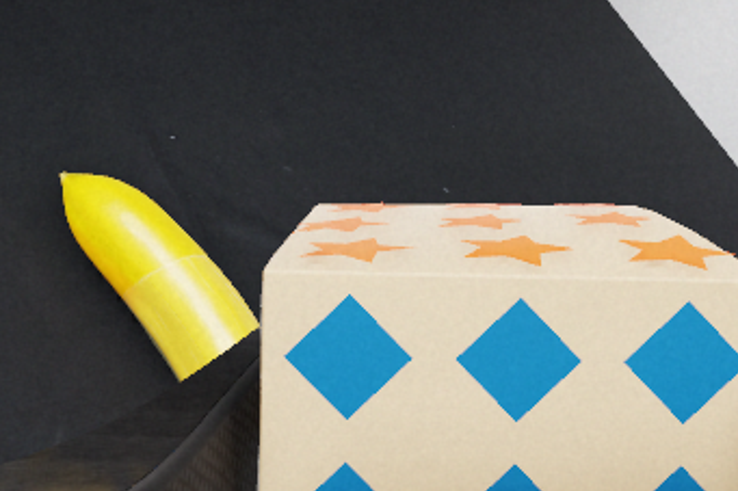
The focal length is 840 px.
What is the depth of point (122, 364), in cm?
32.8
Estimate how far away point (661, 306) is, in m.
0.092
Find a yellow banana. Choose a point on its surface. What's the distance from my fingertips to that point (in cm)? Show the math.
Where the fingertips would meet: at (486, 375), depth ≈ 12.7 cm
Yellow banana: at (109, 226), depth ≈ 33.0 cm
Forward = object depth - fingertip depth = 33.0 - 12.7 = 20.3 cm
Right of the fingertips ≈ -14.0 cm
Down from the fingertips ≈ -0.2 cm
Total distance = sqrt(forward^2 + right^2 + down^2) = sqrt(20.3^2 + (-14.0)^2 + (-0.2)^2) = 24.7 cm
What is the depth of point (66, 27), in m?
0.416
